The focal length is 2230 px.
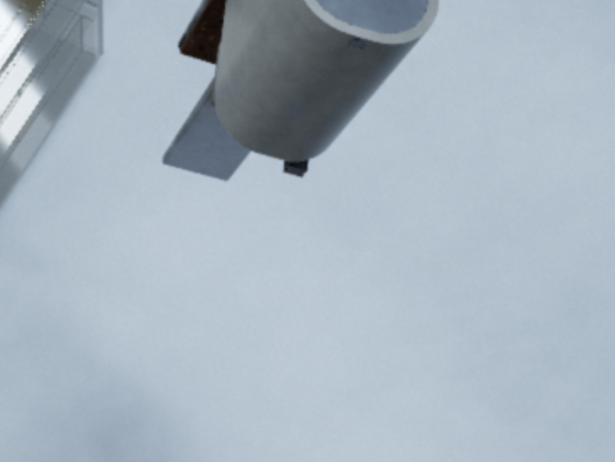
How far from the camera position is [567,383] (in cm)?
101.9

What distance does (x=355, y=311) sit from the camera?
103.0cm

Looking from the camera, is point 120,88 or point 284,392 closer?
point 284,392

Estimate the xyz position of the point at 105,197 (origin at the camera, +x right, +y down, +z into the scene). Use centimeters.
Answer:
(-9.6, -1.6, 105.3)

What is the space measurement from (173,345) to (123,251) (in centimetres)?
5.5

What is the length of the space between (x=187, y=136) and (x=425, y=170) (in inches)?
10.65

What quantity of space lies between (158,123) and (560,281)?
20.7 centimetres

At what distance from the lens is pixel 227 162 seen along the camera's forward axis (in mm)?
839

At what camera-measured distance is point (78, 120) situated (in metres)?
1.075

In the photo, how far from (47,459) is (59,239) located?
0.114m

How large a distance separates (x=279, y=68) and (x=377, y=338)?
33.8 centimetres

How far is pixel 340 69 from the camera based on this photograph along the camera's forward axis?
2.281ft

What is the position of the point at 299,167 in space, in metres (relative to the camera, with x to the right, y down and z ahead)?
(-0.003, -0.021, 0.751)

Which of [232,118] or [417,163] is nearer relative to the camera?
[232,118]

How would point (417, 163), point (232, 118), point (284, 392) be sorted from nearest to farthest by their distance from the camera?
1. point (232, 118)
2. point (284, 392)
3. point (417, 163)

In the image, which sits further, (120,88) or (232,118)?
(120,88)

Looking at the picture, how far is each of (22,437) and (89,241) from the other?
10.7 cm

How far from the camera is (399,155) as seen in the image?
1079 millimetres

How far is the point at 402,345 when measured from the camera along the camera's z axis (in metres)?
1.023

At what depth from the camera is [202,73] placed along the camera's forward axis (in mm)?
1096

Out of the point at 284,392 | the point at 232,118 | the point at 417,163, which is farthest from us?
the point at 417,163

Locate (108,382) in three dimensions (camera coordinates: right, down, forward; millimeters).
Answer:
(-90, 68, 1000)

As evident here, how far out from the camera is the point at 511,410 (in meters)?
1.009
